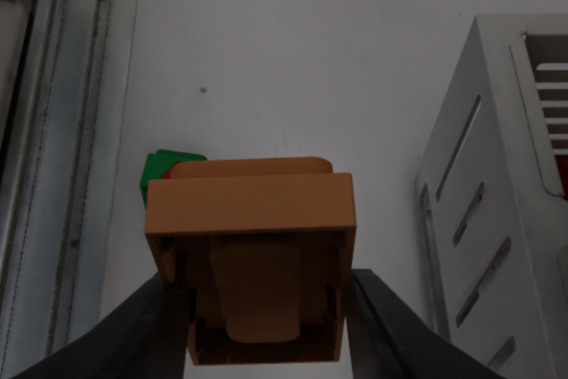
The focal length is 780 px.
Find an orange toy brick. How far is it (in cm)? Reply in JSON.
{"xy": [251, 296], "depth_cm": 14.2}
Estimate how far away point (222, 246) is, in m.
0.125
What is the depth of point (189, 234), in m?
0.117
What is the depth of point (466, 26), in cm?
48.4
